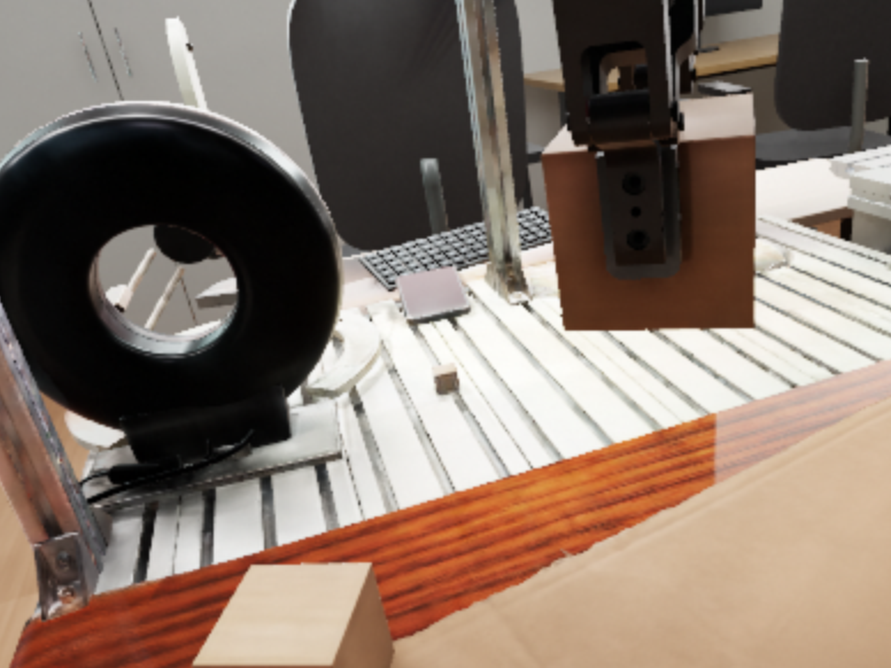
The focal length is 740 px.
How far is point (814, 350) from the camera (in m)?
0.63
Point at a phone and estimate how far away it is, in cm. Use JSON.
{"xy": [437, 299], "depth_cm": 81.5}
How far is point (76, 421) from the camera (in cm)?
65.0
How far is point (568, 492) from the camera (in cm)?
48.8
